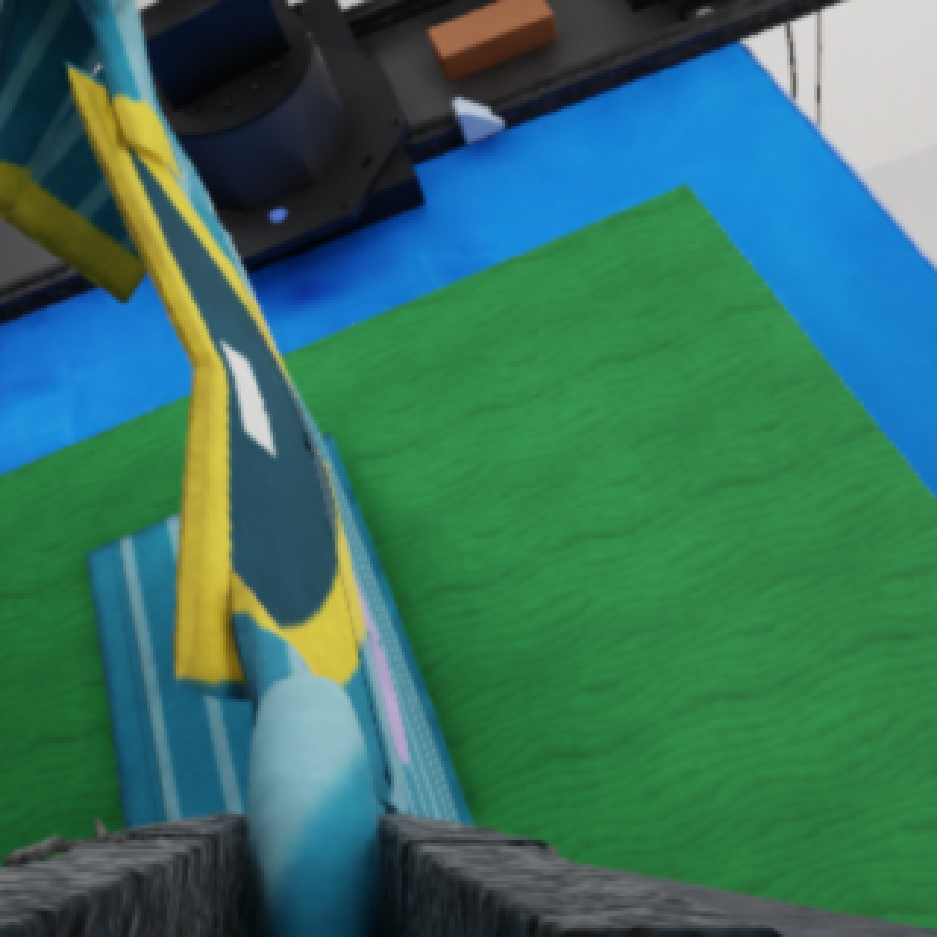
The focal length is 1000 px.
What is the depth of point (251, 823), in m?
0.10
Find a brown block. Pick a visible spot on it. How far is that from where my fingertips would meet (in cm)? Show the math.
Where the fingertips would meet: pixel (313, 841), depth: about 11.1 cm
Brown block: pixel (533, 30), depth: about 75.9 cm
Forward = object depth - fingertip depth = 75.9 - 11.1 = 64.8 cm
Right of the fingertips: about 15.2 cm
Down from the fingertips: about -29.7 cm
Distance = sqrt(forward^2 + right^2 + down^2) = sqrt(64.8^2 + 15.2^2 + (-29.7)^2) = 72.9 cm
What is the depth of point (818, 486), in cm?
41.9
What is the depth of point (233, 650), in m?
0.15
